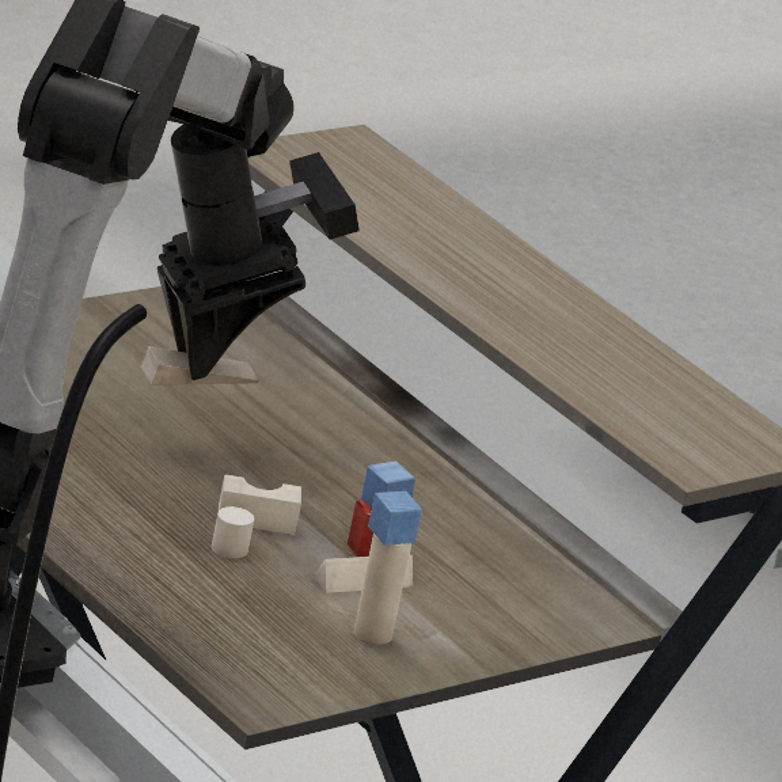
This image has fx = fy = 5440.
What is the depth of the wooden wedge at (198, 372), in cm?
435.2
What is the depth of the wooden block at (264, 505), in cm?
423.1
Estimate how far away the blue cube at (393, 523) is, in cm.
433.2
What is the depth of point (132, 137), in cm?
393.2
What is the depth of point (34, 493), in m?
3.996
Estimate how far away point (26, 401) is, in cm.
397.7
